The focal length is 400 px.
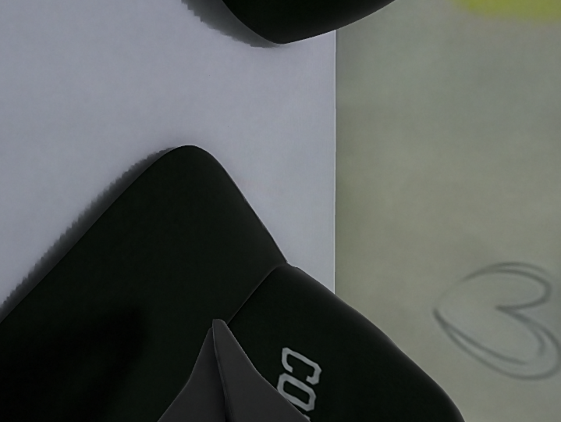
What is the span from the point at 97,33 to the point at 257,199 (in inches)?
5.05

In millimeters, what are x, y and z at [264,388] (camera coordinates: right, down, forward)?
(-4, 33, 81)

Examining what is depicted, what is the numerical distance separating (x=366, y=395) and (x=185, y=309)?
8.1 centimetres

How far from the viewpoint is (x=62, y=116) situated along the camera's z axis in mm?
117

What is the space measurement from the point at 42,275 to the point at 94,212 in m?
0.027

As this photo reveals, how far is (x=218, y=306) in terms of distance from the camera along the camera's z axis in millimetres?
177

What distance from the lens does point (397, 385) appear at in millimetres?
185

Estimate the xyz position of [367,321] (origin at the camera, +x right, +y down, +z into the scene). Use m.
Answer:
(0.039, 0.054, 0.219)

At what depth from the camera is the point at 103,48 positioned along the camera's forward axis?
4.99 inches

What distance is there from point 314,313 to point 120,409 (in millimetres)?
96

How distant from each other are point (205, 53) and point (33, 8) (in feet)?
0.264

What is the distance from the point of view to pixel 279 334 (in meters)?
0.187

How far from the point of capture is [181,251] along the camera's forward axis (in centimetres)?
15.4

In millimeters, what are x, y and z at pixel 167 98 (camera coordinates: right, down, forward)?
(-48, -47, 157)

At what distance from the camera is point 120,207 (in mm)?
127

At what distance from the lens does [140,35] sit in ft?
0.459

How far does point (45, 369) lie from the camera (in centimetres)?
11.6

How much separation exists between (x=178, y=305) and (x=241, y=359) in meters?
0.070
